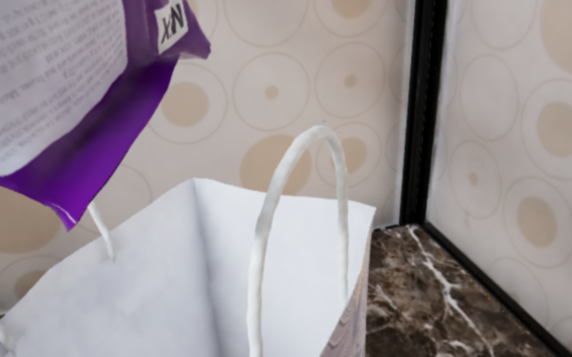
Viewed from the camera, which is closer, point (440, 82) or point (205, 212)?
point (205, 212)

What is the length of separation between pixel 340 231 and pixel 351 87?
1.676 ft

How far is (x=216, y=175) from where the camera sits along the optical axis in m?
0.67

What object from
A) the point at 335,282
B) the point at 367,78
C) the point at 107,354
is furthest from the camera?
the point at 367,78

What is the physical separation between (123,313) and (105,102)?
7.55 inches

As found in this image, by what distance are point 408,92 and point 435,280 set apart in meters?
0.27

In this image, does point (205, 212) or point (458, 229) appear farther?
point (458, 229)

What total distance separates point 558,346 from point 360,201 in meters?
0.33

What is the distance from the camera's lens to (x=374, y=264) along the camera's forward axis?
0.65m

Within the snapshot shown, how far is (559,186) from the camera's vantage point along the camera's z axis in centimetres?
51.9

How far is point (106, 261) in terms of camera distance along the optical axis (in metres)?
0.25

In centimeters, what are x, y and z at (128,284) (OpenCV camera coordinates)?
(-8.6, 5.8, 27.0)

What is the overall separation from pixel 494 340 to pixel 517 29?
33.6 cm

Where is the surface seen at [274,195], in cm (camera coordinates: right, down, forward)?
(-0.3, 0.4, 13.3)

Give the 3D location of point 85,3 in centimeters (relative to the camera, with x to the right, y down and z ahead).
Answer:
(-4.2, -3.7, 10.5)

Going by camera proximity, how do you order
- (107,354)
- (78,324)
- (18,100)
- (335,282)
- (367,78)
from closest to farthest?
(18,100) < (78,324) < (107,354) < (335,282) < (367,78)

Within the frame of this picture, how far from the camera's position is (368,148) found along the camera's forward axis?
2.399 feet

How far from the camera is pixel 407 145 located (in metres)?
0.73

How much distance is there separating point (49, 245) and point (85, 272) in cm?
45.1

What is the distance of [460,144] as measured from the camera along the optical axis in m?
0.67

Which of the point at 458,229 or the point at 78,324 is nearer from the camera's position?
the point at 78,324

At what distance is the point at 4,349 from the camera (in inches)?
7.82

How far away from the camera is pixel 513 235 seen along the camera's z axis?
597 millimetres
